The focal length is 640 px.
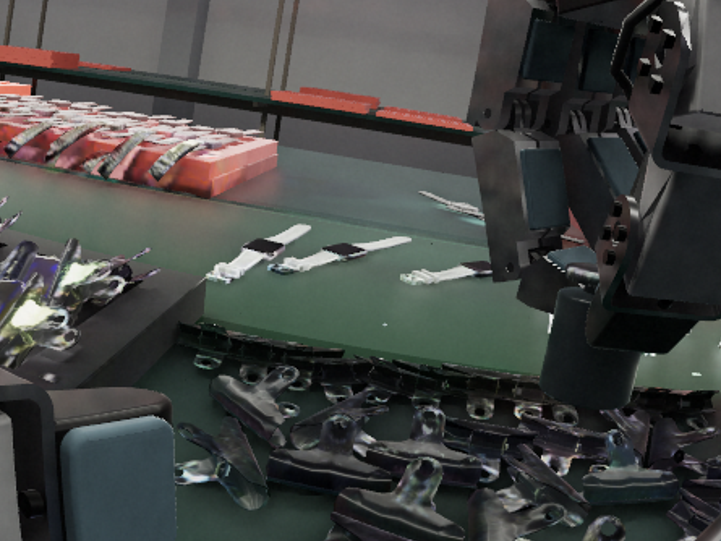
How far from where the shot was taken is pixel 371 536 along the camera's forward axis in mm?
229

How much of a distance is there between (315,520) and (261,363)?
0.14 m

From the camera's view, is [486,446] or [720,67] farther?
[486,446]

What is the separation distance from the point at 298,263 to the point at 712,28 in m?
0.51

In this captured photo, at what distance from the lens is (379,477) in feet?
0.89

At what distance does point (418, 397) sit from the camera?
37.0cm

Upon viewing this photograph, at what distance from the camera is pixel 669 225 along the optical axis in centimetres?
12.6

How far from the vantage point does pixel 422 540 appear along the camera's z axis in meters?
0.24

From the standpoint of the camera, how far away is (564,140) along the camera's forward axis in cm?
23.9

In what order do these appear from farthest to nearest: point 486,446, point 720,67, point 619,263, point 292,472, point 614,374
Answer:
point 486,446 > point 292,472 > point 614,374 > point 619,263 > point 720,67

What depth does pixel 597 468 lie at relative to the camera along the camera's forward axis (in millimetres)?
317

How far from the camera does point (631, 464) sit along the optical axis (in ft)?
0.96

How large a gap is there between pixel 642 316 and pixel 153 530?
0.12 metres

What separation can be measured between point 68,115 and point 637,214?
37.48 inches

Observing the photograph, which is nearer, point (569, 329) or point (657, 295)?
point (657, 295)

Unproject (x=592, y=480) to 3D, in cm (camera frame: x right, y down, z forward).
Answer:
(10.9, 10.4, 28.2)

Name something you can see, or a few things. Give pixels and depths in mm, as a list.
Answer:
- red-orange holder [114, 157]: 786 mm

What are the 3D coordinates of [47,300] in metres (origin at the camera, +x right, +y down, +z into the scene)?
(-0.166, 0.021, 0.313)
